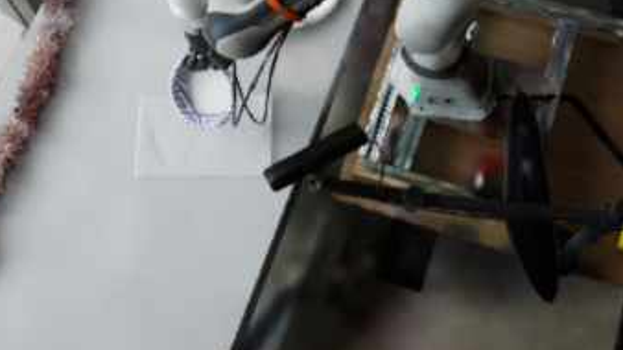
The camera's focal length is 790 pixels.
The point at (257, 253) is how far from the camera in feet? Just the number.
Answer: 5.2
The point at (295, 126) is how far from the camera in feet? Just the number.
Answer: 5.5
The point at (487, 98) is how far from the camera in feet? Just the number.
Answer: 5.5
The point at (225, 172) is how far from the camera in feet? Just the number.
Answer: 5.3
The point at (410, 34) is how far from the camera in feet? Just the number.
Answer: 4.4
